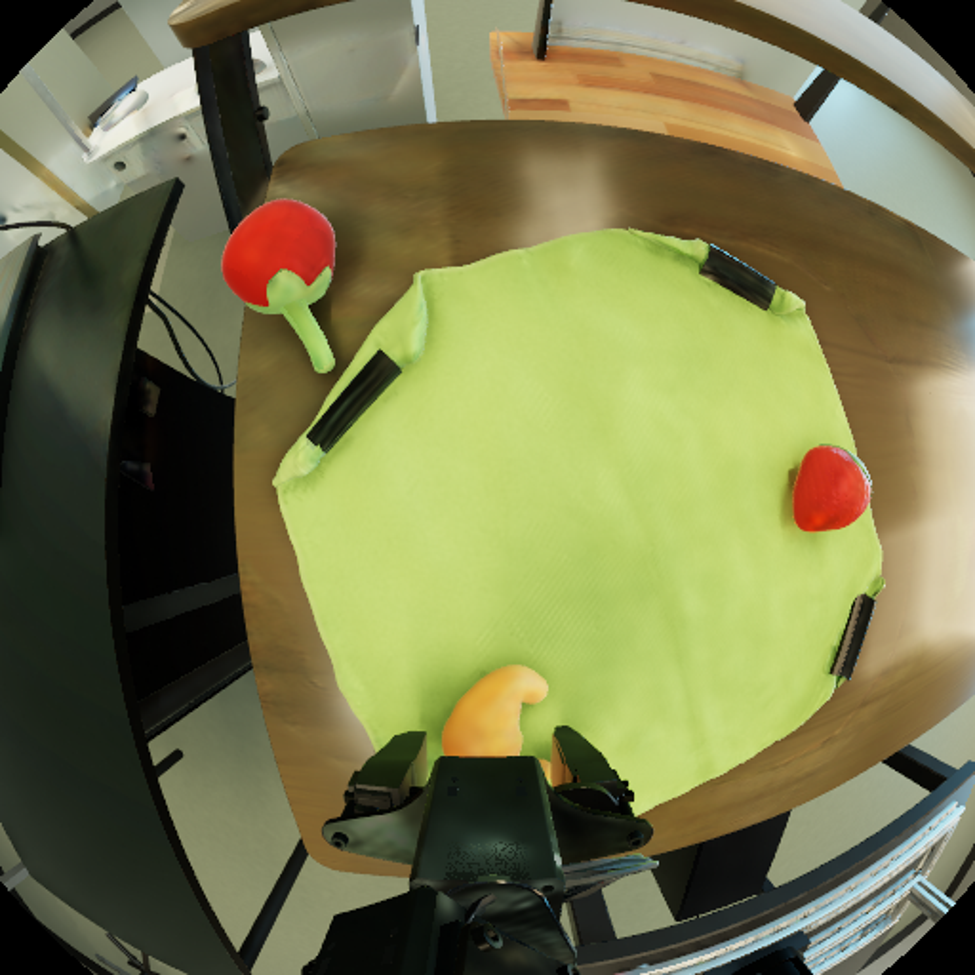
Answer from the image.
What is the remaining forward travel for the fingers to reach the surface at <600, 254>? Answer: Something like 0.5 in.
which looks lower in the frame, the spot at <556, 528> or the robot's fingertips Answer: In the frame, the robot's fingertips appear lower than the spot at <556, 528>.
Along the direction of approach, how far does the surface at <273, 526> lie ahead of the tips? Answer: Roughly 0.6 in.
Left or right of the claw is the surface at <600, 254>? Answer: It's right for the surface at <600, 254>.
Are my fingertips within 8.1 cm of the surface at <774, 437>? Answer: No.
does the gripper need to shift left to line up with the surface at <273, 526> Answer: Yes.
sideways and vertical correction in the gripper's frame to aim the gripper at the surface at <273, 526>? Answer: It's 3.9 in to the left and 3.7 in up in the gripper's frame.
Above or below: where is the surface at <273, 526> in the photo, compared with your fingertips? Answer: The surface at <273, 526> appears above the fingertips in the photo.
